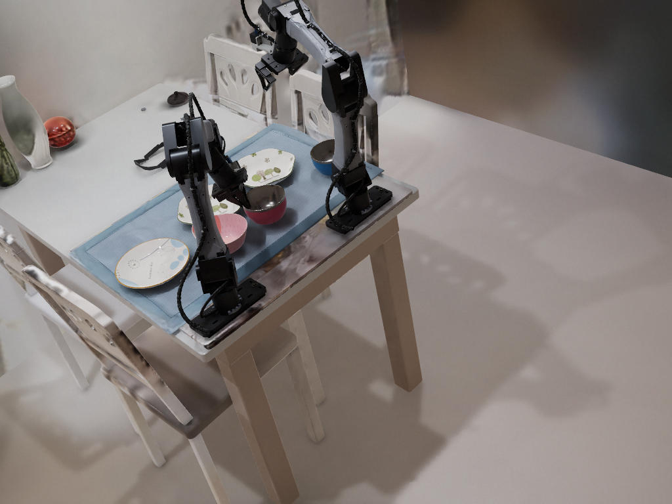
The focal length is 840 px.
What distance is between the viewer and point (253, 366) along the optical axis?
6.950 ft

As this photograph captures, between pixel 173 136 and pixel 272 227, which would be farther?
pixel 272 227

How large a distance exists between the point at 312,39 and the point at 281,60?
208mm

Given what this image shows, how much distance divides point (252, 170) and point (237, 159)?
0.336 feet

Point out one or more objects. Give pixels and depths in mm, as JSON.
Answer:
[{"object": "round white plate", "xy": [159, 256], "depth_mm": 2243}, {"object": "silver-lined magenta bowl", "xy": [263, 198], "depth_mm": 2296}, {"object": "white vase", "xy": [35, 146], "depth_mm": 2683}, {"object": "chair", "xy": [193, 400], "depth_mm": 2218}]

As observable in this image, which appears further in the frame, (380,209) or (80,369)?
(80,369)

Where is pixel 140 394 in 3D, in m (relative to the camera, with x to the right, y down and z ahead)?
(-0.529, 0.385, 2.273)

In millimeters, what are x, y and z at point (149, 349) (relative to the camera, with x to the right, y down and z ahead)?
(-535, 279, 2402)

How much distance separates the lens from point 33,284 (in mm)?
2092

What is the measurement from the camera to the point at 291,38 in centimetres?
207.6

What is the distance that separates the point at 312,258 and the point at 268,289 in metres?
0.147

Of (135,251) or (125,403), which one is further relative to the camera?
(125,403)

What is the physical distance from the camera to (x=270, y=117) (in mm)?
2838

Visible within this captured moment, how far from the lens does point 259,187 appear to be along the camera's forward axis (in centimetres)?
228.4

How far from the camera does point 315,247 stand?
85.32 inches

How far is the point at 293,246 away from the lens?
2.188 meters

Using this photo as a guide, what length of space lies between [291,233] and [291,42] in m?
0.490

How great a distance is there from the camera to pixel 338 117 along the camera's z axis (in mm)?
2001
